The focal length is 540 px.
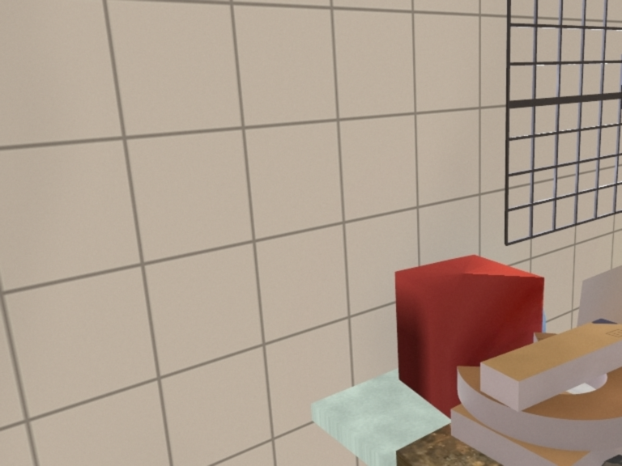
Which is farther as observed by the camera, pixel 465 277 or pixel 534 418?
pixel 465 277

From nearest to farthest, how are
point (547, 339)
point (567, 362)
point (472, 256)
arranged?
point (567, 362)
point (547, 339)
point (472, 256)

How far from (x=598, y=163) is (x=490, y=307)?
469mm

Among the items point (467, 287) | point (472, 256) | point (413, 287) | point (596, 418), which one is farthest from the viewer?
point (472, 256)

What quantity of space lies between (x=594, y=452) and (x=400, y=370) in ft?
1.55

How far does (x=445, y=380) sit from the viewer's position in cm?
105.1

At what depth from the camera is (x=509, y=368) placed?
835mm

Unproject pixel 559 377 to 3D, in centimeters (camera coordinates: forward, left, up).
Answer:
(83.9, -38.7, -22.5)

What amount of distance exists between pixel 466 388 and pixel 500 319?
0.683ft

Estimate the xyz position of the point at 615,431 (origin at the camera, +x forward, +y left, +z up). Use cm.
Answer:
(77.9, -44.1, -28.8)

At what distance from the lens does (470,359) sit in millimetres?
1043

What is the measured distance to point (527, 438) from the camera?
31.91 inches

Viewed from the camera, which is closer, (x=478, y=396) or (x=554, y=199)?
(x=478, y=396)

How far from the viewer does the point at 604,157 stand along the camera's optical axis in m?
1.23

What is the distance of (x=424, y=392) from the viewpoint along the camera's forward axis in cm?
112.9

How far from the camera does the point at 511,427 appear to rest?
0.82m

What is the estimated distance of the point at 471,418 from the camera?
0.88 metres

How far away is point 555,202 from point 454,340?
0.39m

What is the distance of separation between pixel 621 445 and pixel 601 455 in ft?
0.11

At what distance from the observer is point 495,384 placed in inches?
33.04

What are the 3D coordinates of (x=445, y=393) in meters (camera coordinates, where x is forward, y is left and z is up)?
(1.060, -0.264, -0.316)

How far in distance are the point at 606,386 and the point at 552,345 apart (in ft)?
0.32

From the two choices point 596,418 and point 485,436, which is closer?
point 596,418
